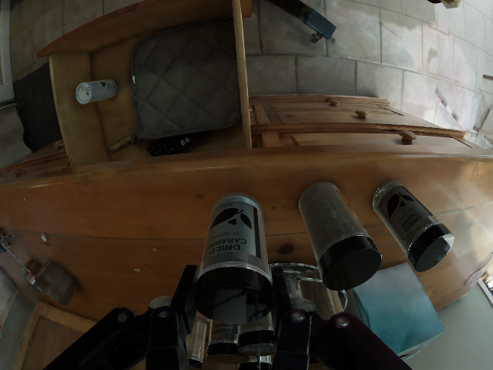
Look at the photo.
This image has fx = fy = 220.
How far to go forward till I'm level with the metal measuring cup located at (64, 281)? Approx. 10.7 centimetres
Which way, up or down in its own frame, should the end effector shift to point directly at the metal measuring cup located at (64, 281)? Down
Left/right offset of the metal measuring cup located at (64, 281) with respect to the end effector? 31.0 centimetres to the left
